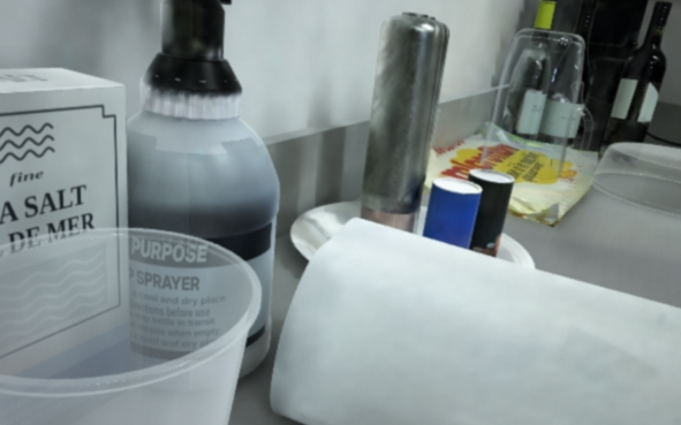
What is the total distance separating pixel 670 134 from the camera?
52.41 inches

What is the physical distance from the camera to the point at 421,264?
0.289 metres

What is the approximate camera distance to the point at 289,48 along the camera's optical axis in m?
0.510

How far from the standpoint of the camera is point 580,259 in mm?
578

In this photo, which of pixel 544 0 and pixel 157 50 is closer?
pixel 157 50

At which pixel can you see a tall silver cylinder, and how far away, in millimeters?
[413, 82], 423 millimeters

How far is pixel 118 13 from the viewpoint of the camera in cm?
34.0

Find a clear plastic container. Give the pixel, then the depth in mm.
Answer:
[643, 176], 807 mm

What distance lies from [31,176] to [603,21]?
48.85 inches

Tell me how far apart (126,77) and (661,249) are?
1.960 feet

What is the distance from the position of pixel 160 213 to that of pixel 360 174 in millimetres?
417

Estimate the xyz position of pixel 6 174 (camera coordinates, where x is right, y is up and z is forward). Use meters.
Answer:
(-0.133, 0.015, 0.222)

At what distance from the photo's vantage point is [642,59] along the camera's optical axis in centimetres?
102.8

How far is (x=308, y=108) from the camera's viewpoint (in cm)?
56.6

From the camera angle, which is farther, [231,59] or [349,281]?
[231,59]

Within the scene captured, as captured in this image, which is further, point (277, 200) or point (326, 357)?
point (277, 200)

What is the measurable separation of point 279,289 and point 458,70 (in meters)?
0.674

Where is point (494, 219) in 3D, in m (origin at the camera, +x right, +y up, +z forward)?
(0.138, -0.006, 0.493)

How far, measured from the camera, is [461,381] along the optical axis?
0.245m

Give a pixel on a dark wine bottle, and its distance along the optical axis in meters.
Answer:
(634, 112), 1.052 meters
